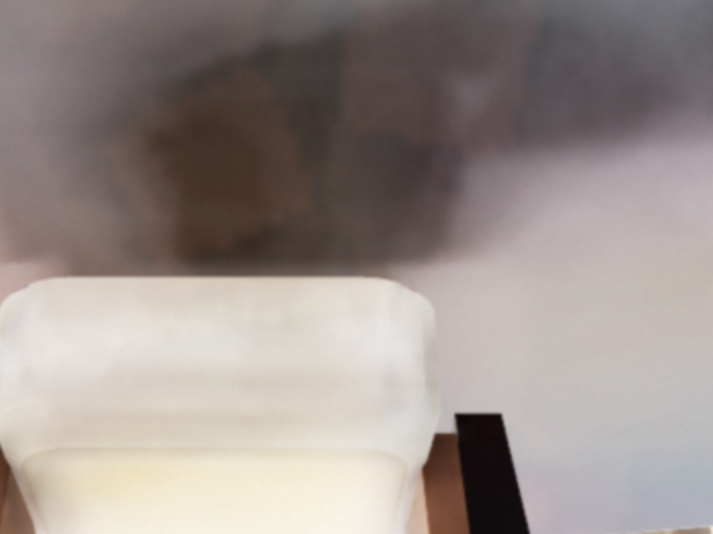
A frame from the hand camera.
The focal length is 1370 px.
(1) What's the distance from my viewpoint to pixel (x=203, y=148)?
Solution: 11.6 centimetres.
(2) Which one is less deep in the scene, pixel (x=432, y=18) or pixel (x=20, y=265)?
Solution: Pixel (x=432, y=18).
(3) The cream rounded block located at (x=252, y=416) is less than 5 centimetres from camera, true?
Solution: No.
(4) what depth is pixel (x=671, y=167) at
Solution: 12.1 centimetres.
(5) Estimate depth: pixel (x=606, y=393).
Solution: 15.8 centimetres.
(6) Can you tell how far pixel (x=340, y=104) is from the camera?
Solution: 11.2 centimetres.
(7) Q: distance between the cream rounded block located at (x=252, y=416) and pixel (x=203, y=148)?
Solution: 2.8 centimetres.
